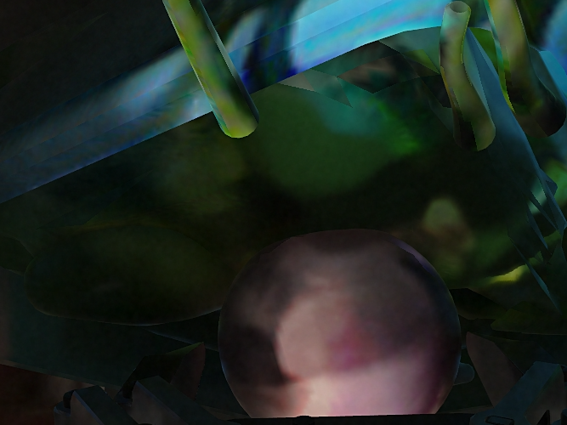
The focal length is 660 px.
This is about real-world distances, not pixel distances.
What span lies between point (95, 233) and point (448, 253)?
121 millimetres

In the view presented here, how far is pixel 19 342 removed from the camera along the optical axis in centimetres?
28.5

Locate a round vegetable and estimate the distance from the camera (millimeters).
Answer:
(357,357), 178 millimeters

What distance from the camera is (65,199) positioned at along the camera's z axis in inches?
7.74

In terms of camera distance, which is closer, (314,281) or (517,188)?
(314,281)

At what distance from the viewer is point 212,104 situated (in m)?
0.11

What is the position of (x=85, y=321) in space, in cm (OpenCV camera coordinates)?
(-9.1, 5.0, 31.2)

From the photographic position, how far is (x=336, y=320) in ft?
0.58

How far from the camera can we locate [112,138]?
13.8 cm

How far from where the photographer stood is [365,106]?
6.38 inches

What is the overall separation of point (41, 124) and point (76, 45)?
0.200ft

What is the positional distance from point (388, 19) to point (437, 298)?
109mm

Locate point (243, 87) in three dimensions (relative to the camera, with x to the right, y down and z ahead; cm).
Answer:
(-0.7, -2.1, 11.2)

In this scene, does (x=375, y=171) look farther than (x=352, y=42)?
Yes

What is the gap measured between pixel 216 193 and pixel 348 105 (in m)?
0.05

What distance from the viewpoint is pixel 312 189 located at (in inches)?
7.05

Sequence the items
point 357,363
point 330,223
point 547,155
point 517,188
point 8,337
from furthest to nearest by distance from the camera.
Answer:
point 547,155, point 8,337, point 517,188, point 330,223, point 357,363

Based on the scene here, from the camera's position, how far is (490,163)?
20.2cm
